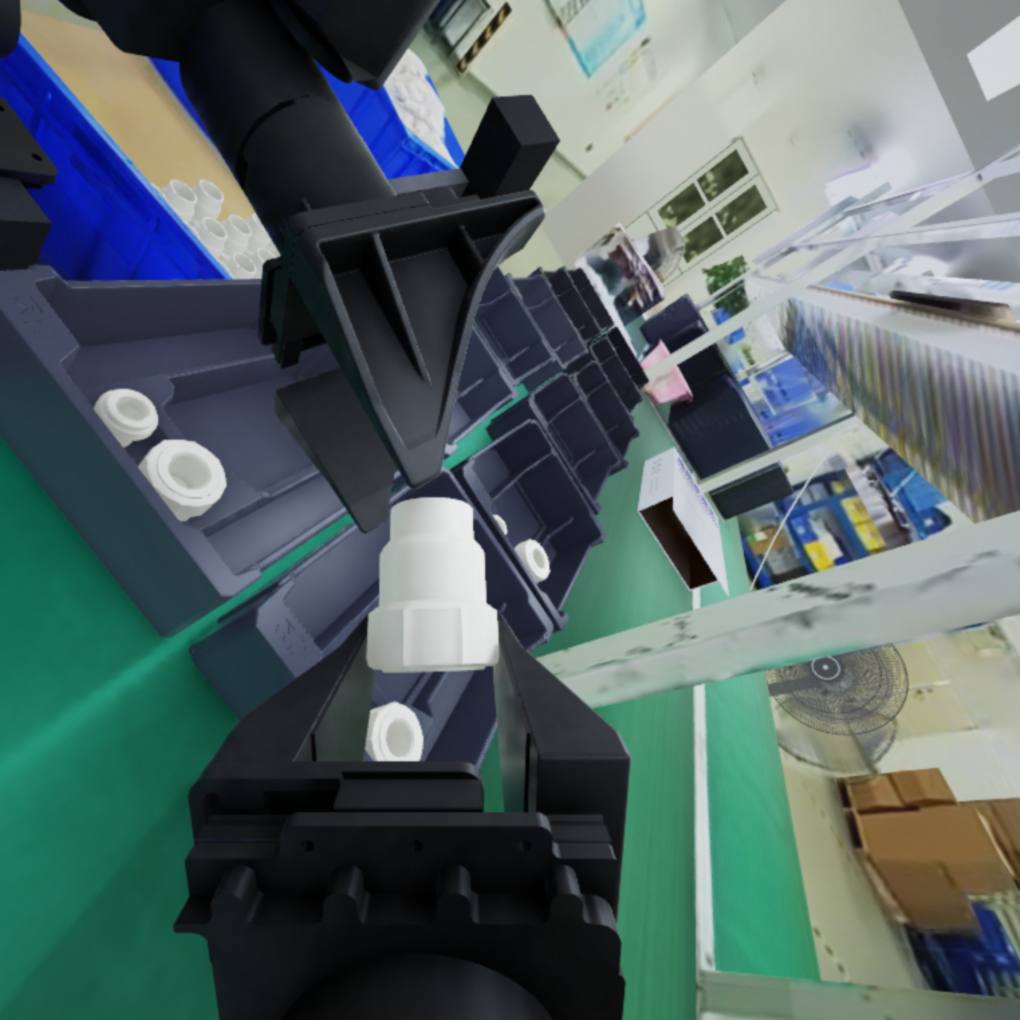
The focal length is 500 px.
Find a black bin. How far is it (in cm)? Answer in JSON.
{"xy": [579, 449], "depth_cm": 95.7}
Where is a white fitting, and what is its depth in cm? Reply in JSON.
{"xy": [430, 579], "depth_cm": 15.8}
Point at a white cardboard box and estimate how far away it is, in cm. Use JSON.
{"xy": [660, 493], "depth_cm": 116.5}
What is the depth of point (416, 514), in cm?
16.8
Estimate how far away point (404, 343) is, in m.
0.17
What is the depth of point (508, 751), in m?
0.14
